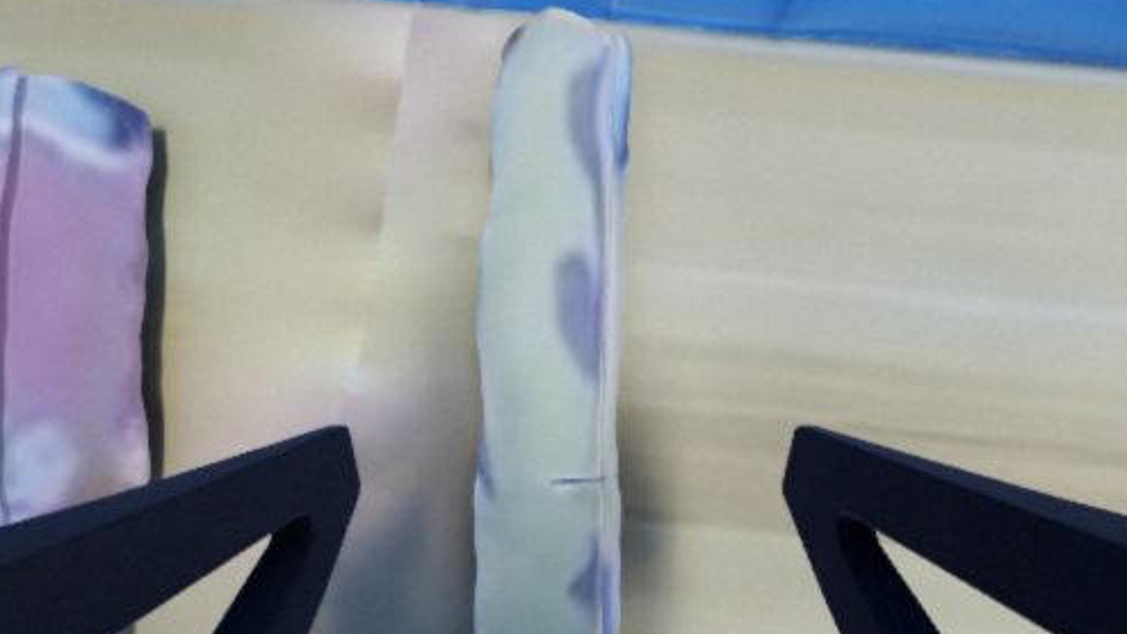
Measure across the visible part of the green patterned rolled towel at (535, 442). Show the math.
Actual span ≈ 3.9 cm
Opposite edges: (481, 441), (615, 444)
Span in pixels = sqrt((615 - 481)^2 + (444 - 441)^2) = 134 px
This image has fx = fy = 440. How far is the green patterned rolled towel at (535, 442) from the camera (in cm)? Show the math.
Distance from the camera = focal length * actual span / span in pixels = 440 * 3.9 / 134 = 12.8 cm
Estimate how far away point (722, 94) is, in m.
0.167
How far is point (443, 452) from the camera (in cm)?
15.6
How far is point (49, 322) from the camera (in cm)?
12.8
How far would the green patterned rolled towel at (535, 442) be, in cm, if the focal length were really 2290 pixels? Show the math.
Distance from the camera = focal length * actual span / span in pixels = 2290 * 3.9 / 134 = 66.6 cm
